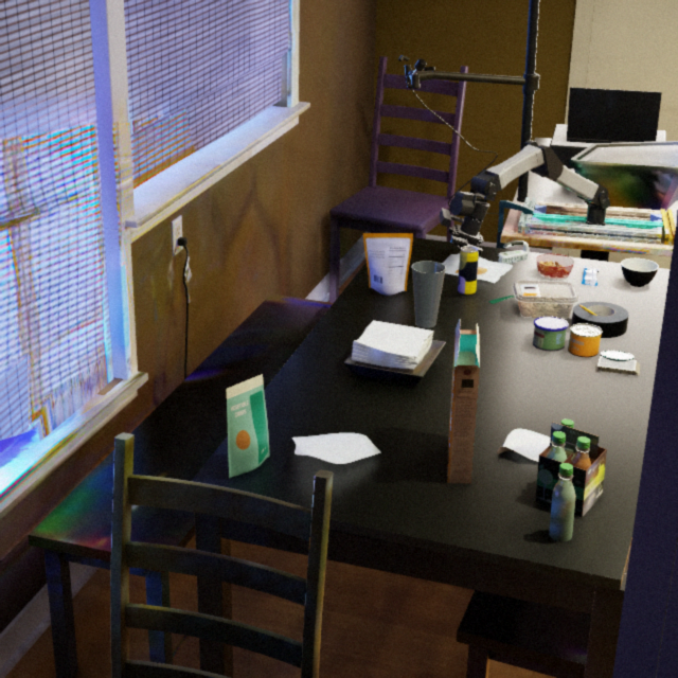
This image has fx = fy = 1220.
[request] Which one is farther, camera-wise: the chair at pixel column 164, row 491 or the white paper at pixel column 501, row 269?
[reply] the white paper
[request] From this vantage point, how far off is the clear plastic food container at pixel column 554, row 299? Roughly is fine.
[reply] approx. 3.5 metres
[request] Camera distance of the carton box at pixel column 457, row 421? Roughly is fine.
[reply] approx. 2.6 metres
